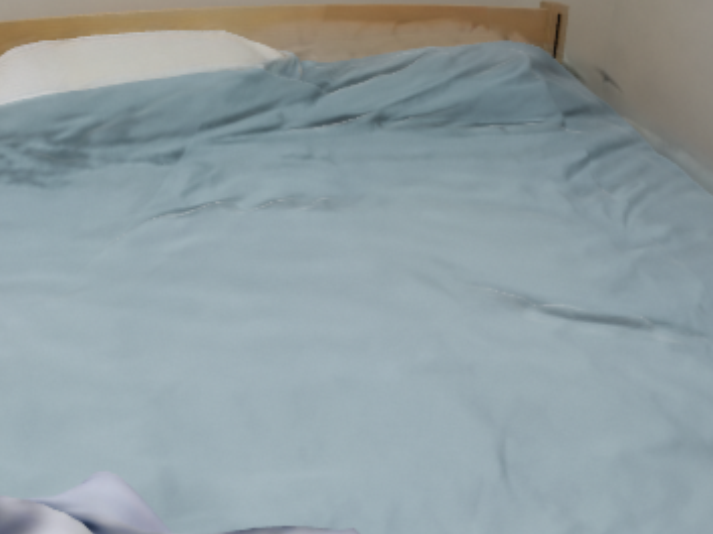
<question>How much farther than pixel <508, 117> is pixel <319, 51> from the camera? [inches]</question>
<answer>That's about 12.9 inches.</answer>
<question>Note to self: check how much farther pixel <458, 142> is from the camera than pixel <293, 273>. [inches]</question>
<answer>It's 15.3 inches deeper.</answer>
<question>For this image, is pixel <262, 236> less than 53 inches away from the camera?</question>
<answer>Yes.</answer>
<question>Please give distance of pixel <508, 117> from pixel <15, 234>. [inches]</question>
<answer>They're about 37.6 inches apart.</answer>
